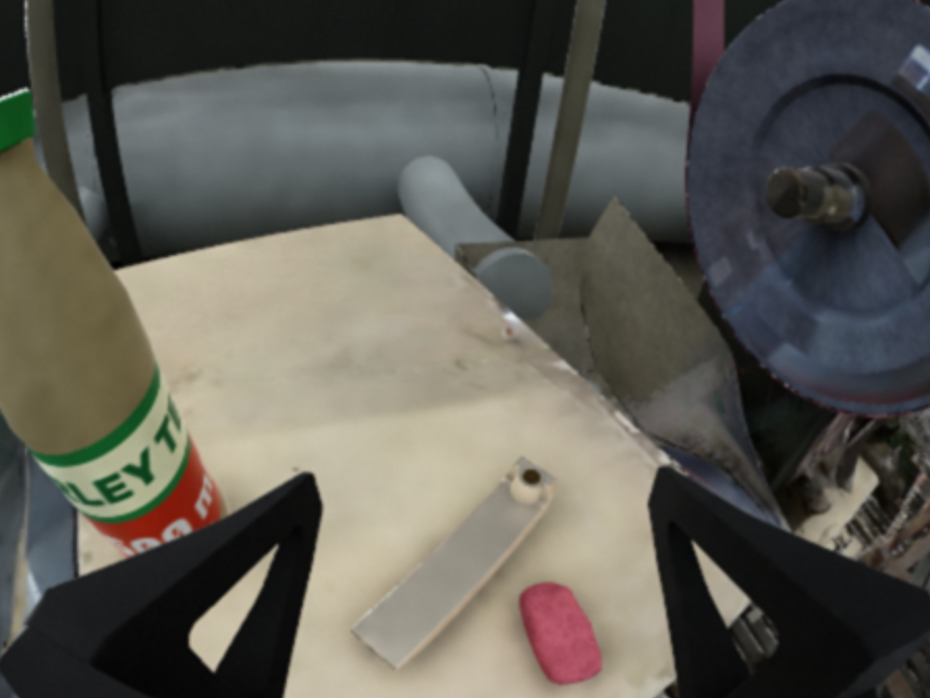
Give me the side offset to the large blue-grey disc at (904, 210), measured from the fingertips. Round it. Answer: Right by 28 cm.
Give me the side offset to the pinkish-red rounded block at (563, 640), measured from the fingertips. Round it. Answer: Right by 4 cm.
Give me the side offset to the spot at pixel (140, 333), measured from the fingertips. Round it. Answer: Left by 12 cm.
